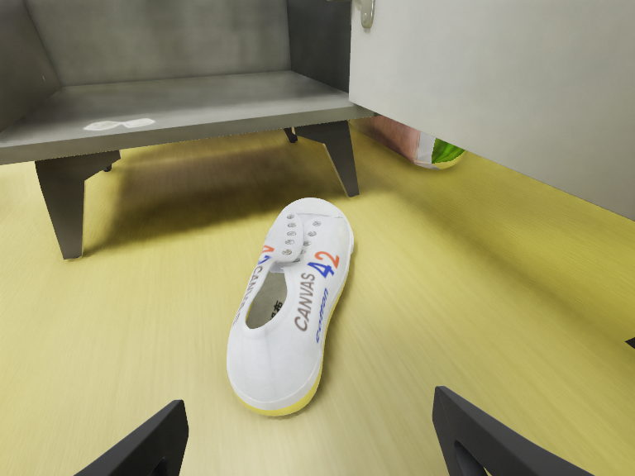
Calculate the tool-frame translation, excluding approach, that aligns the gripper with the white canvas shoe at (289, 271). Left by 14 mm, down by 20 mm
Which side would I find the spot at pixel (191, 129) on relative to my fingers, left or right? Left
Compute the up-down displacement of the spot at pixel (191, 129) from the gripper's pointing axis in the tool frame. Up by 93 mm
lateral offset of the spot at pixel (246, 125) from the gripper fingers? Left by 59 mm
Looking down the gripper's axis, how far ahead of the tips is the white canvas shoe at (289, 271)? Approx. 159 mm
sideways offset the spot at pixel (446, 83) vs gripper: Right by 105 mm
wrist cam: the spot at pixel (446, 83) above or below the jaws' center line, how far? Up by 123 mm
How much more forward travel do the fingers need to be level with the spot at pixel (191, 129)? Approx. 246 mm
